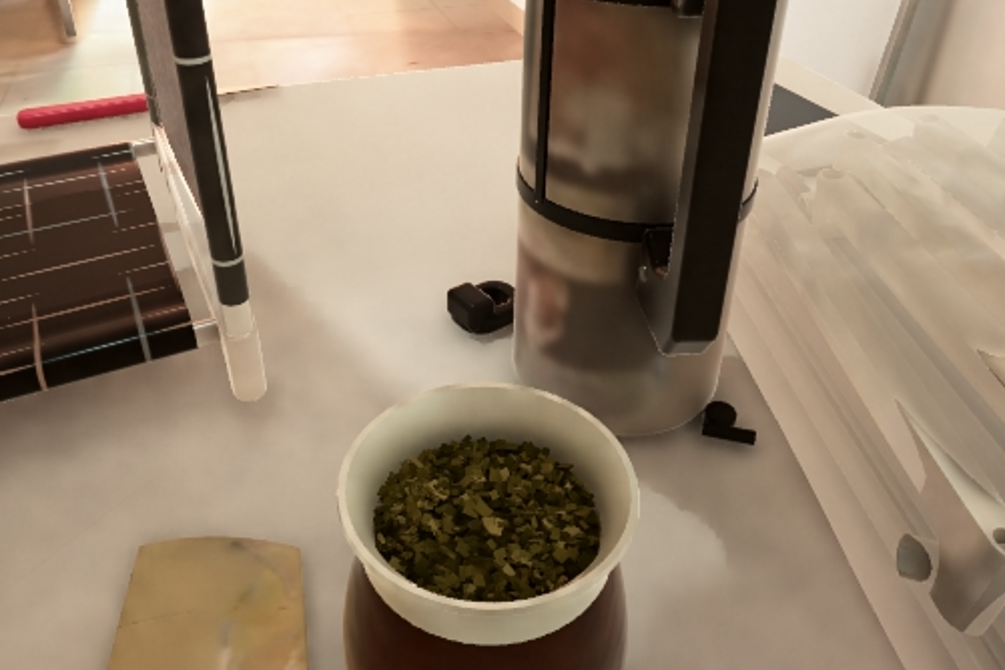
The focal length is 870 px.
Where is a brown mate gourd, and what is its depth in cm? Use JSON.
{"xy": [532, 662], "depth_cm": 22.5}
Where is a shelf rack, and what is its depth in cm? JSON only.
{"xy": [5, 253], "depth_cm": 44.0}
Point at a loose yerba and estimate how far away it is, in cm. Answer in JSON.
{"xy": [510, 488], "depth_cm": 25.2}
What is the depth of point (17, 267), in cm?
42.8
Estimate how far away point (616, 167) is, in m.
0.33
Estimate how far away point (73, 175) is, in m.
0.52
